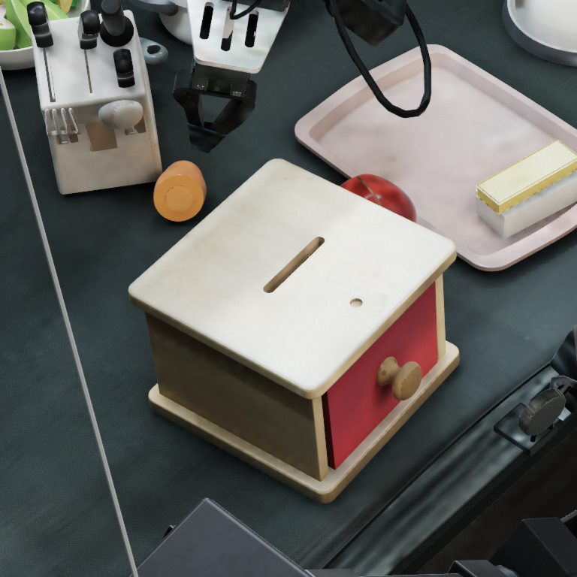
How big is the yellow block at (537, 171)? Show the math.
Real size ≈ 7.7 cm
Opposite edges: (483, 202), (573, 151)
Size in the image = √((573 − 483)² + (202 − 151)²) = 103 px
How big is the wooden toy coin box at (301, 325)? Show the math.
Real size ≈ 19.5 cm
Opposite edges: (167, 251), (429, 396)
Size in the image = √((429 − 167)² + (396 − 251)²) = 299 px
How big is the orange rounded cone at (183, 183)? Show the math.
Real size ≈ 4.6 cm
Opposite edges: (166, 219), (194, 163)
Size in the image = √((194 − 166)² + (219 − 163)²) = 63 px
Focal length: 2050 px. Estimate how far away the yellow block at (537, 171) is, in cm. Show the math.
Depth = focal length × real size ÷ size in the image = 2050 × 7.7 ÷ 103 = 153.3 cm
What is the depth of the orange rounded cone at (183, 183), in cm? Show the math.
Depth = focal length × real size ÷ size in the image = 2050 × 4.6 ÷ 63 = 149.7 cm
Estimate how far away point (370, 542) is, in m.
1.260
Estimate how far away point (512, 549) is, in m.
0.898
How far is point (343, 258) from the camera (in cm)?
127.4
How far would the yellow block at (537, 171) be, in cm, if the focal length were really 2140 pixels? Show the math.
Depth = focal length × real size ÷ size in the image = 2140 × 7.7 ÷ 103 = 160.0 cm
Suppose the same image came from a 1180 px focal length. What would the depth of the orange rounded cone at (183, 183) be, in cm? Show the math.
Depth = focal length × real size ÷ size in the image = 1180 × 4.6 ÷ 63 = 86.2 cm
